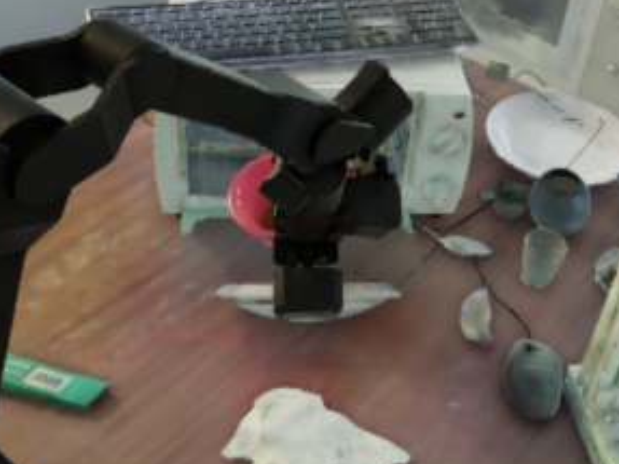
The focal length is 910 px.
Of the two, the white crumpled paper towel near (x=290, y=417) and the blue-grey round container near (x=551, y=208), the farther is the blue-grey round container.
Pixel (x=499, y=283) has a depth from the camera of 108.6 cm.
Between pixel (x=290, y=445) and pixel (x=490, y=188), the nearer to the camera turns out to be pixel (x=290, y=445).
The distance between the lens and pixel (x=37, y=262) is 108.3 cm.
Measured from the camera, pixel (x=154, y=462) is 89.3 cm away.
